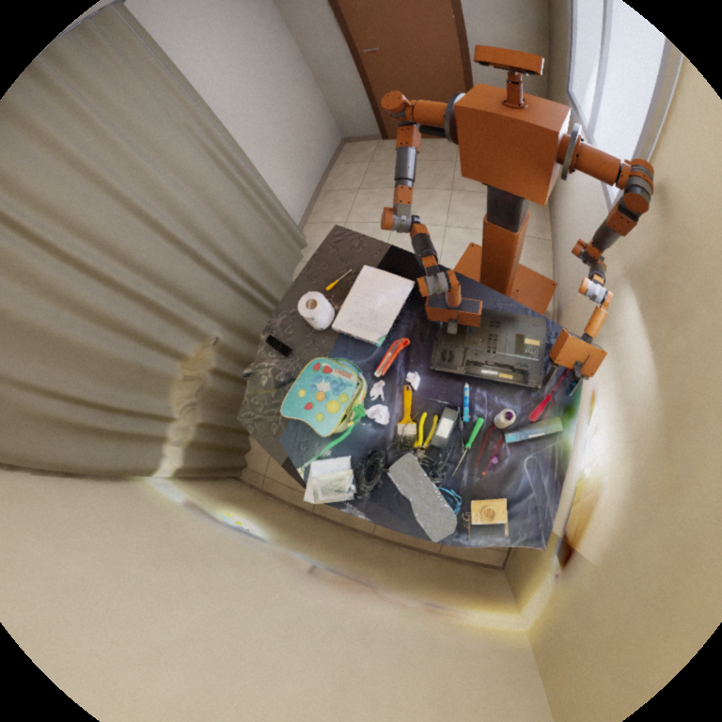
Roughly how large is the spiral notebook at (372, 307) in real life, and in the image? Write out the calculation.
Real size ≈ 28.1 cm
Edge pixels: (357, 338), (391, 273)
Size in the image = sqrt((391 - 357)^2 + (338 - 273)^2) = 73 px
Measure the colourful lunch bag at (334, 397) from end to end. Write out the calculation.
Real size ≈ 25.4 cm
Edge pixels: (297, 377), (365, 414)
Size in the image = sqrt((365 - 297)^2 + (414 - 377)^2) = 77 px
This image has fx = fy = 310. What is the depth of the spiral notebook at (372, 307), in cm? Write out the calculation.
Depth = focal length * real size / size in the image = 310 * 28.1 / 73 = 119.3 cm
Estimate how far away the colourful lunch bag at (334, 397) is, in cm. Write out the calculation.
Depth = focal length * real size / size in the image = 310 * 25.4 / 77 = 102.3 cm
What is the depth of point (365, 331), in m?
1.095
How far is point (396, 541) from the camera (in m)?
1.527
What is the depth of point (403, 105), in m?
0.682
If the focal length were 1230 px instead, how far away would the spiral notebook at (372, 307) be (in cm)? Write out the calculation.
Depth = focal length * real size / size in the image = 1230 * 28.1 / 73 = 473.5 cm
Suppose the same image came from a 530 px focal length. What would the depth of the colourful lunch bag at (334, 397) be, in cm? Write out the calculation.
Depth = focal length * real size / size in the image = 530 * 25.4 / 77 = 174.8 cm
